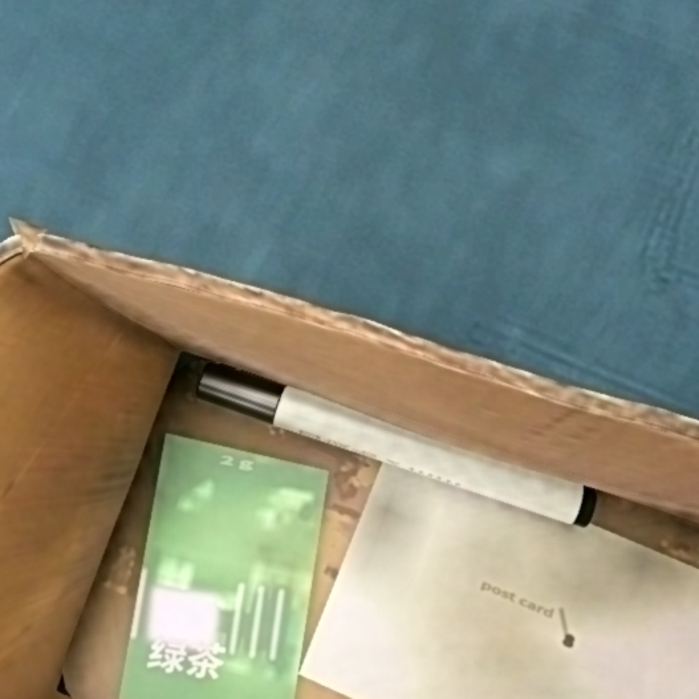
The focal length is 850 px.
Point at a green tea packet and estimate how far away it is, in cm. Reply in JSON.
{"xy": [192, 622], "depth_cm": 29.7}
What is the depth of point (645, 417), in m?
0.163
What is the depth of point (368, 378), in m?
0.202
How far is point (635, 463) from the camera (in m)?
0.191
